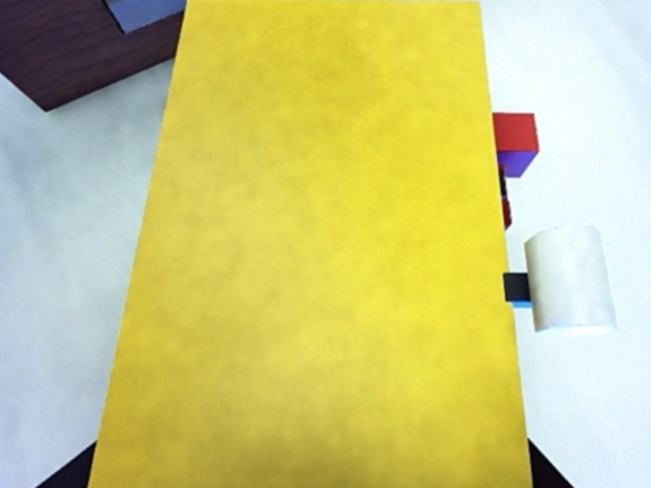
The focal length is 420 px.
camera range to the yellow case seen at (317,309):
8.0cm
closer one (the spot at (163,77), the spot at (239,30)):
The spot at (239,30)
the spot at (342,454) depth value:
7.1cm
